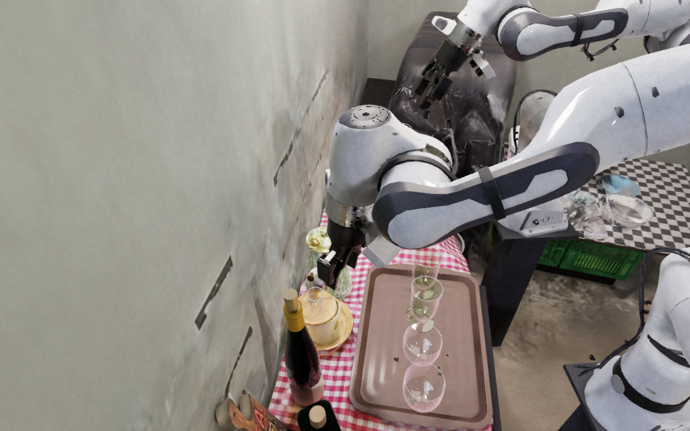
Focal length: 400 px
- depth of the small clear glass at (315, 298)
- 93 centimeters
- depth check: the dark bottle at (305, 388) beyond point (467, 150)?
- No
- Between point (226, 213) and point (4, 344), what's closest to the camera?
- Point (4, 344)
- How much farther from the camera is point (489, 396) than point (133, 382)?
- 46 centimeters
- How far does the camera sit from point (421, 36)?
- 169 centimeters
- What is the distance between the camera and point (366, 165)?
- 54 centimeters
